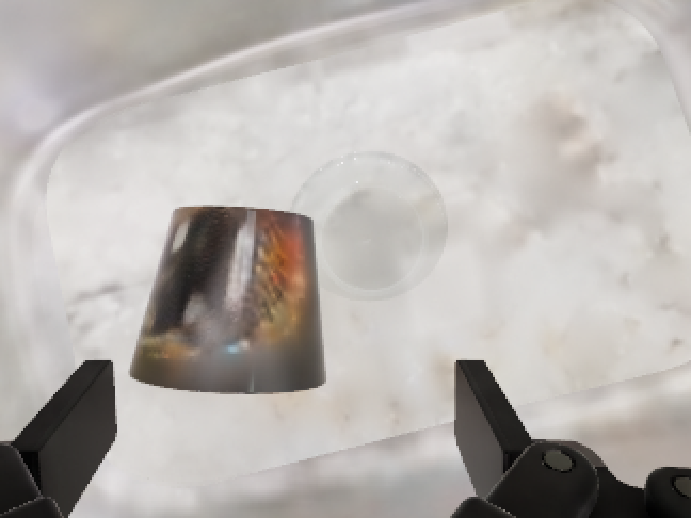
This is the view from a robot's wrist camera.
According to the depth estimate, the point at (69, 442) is 12.4 centimetres from the camera.
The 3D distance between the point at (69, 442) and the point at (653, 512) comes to 10.9 centimetres.
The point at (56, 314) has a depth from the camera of 33.6 centimetres.
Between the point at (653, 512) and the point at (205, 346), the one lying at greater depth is the point at (205, 346).
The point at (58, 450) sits 11.9 centimetres from the camera.
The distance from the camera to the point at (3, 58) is 25.4 centimetres.
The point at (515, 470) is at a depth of 10.3 centimetres.
